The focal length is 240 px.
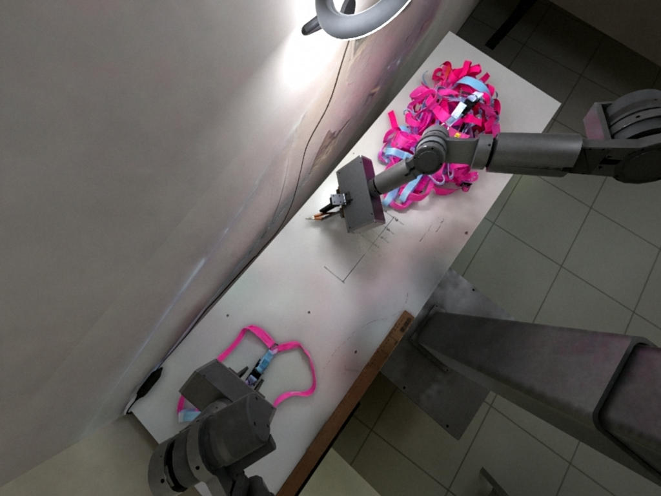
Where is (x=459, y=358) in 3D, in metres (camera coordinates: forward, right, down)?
(0.631, 0.345, 0.293)

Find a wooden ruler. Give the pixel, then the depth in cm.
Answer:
(338,413), 58.5 cm

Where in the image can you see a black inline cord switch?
(142, 389)

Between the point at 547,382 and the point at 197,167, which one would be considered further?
the point at 547,382

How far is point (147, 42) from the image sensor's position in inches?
8.54

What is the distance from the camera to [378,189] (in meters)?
0.514

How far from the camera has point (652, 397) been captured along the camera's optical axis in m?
0.288

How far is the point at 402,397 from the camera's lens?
1.272 m

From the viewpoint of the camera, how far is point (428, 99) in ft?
2.122

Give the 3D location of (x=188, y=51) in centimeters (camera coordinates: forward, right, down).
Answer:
(25.1, -15.0, -20.9)

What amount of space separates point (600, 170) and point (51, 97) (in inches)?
27.42

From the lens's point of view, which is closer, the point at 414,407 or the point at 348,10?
the point at 348,10

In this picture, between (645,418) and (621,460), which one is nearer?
(645,418)

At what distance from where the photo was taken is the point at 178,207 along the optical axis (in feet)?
1.190

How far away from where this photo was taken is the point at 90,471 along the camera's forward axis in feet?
1.523

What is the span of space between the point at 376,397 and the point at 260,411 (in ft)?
3.905

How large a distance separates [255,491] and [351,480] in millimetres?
1145

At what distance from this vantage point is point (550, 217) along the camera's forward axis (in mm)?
1499

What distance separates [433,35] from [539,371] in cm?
148.7
